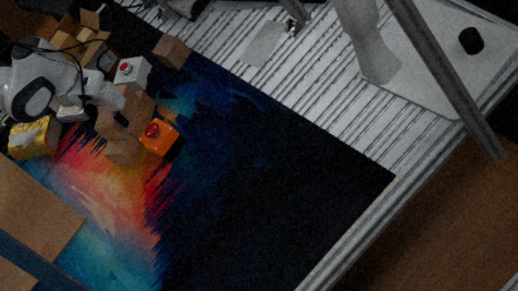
Would you mind estimating how wide the orange button box at (168, 137) is? Report lengths in m.
0.10 meters.
how wide is the wooden block at (116, 156), more than 0.03 meters?
Yes.
So how far is the orange button box at (168, 137) from the wooden block at (116, 156)? Report lengths in m.
0.15 meters.
Report the depth value at the wooden block at (116, 156). Report lengths in m.
2.44 meters.
